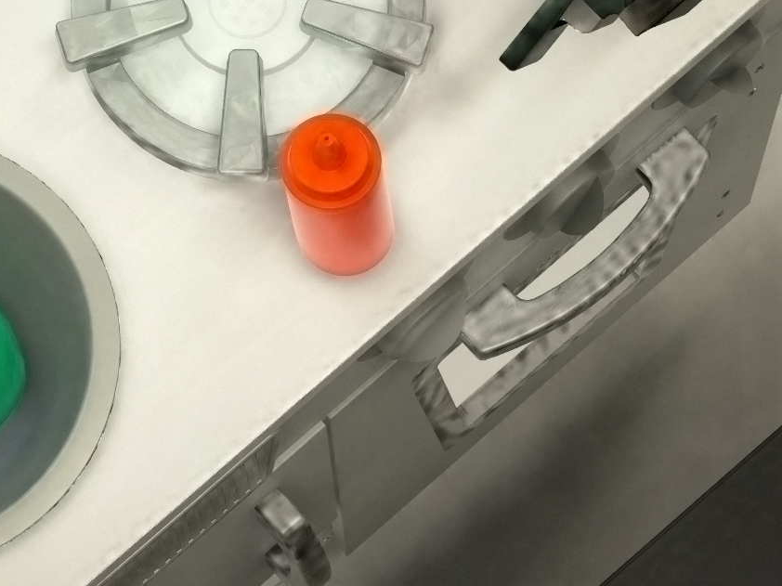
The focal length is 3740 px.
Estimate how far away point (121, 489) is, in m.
1.345
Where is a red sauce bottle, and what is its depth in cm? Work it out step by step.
Position in the image: (335, 223)
Edge pixels: (289, 204), (386, 185)
Span in the image = sqrt((386 - 289)**2 + (204 - 185)**2) = 99 px
Actual span ~ 3.5 cm
Distance = focal length * actual span / span in the image = 3740 * 3.5 / 99 = 132.2 cm
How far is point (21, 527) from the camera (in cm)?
133.9
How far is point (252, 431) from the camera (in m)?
1.349
